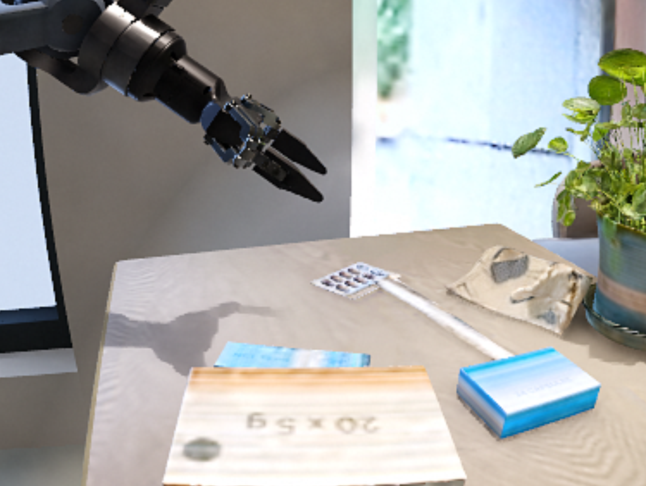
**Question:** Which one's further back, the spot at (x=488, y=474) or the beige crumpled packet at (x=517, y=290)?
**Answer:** The beige crumpled packet at (x=517, y=290)

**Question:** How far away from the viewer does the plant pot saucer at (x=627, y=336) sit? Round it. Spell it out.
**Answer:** Twenty-one inches

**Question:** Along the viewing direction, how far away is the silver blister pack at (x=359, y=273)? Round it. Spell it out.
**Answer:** Twenty-eight inches

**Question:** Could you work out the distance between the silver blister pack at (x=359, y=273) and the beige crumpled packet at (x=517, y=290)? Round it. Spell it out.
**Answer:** Eight inches

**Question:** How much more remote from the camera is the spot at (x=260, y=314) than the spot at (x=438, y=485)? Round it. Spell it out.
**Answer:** Nineteen inches

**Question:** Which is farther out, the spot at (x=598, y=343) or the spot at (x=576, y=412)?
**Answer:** The spot at (x=598, y=343)

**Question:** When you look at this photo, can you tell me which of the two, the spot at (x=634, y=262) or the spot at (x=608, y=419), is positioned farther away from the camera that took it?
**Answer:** The spot at (x=634, y=262)

